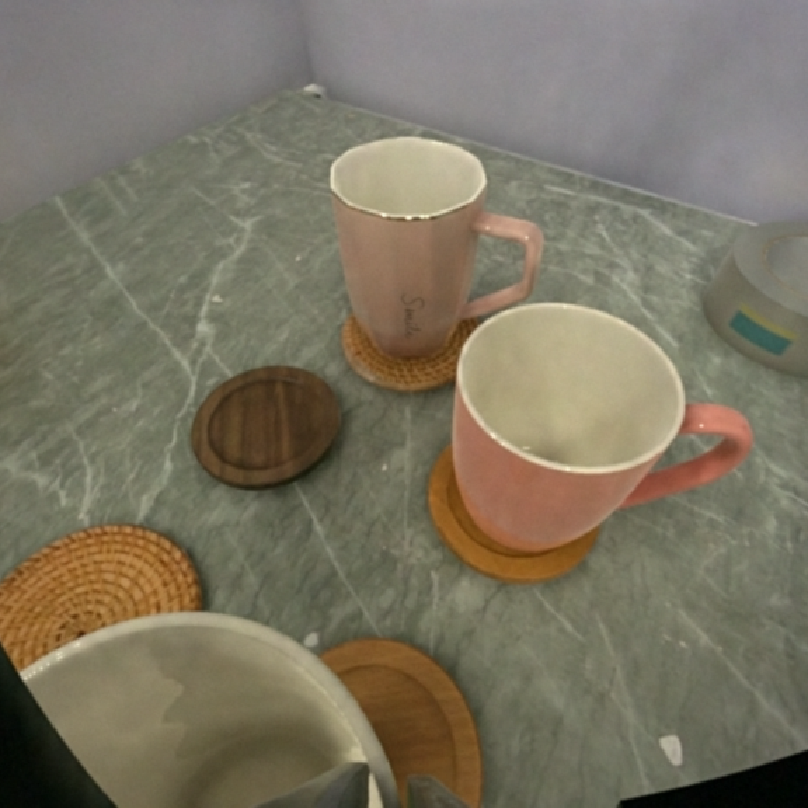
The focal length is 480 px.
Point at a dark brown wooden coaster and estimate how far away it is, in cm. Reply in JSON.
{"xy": [271, 439], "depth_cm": 28.7}
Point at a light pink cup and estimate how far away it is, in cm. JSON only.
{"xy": [415, 225], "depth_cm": 23.0}
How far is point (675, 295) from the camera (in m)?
0.371
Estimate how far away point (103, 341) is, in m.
0.349
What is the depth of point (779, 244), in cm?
34.1
